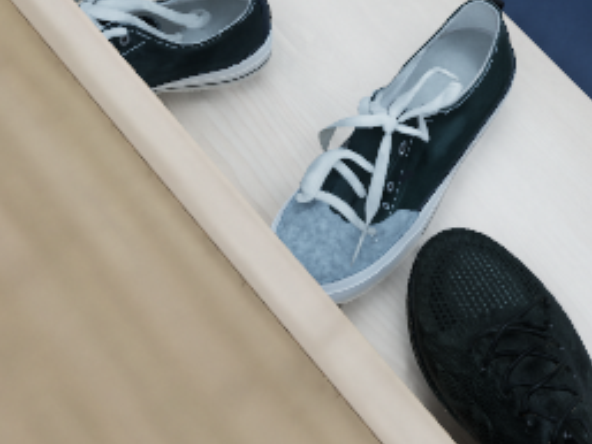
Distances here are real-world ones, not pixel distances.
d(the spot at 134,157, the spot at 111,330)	0.075 metres.
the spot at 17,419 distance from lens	0.473 metres.
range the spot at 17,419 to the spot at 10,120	0.129 metres.
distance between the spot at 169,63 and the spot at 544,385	0.349 metres.
